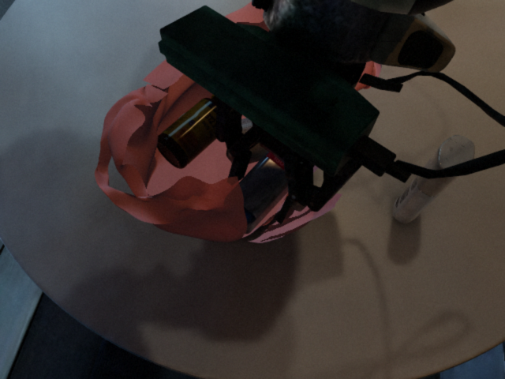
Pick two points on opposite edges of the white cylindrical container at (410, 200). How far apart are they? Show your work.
Physical size ≈ 2.9 cm
Opposite edges: (402, 193), (422, 210)
Apparent size = sqrt((422 - 402)^2 + (210 - 193)^2) = 26 px
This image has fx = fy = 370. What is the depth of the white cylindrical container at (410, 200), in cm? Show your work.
Distance = focal length * physical size / apparent size = 370 * 2.9 / 26 = 41.3 cm
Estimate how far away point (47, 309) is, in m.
1.38
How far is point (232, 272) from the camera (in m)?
0.40
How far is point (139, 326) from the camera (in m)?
0.38
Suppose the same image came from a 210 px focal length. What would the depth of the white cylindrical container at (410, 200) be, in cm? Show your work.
Distance = focal length * physical size / apparent size = 210 * 2.9 / 26 = 23.4 cm
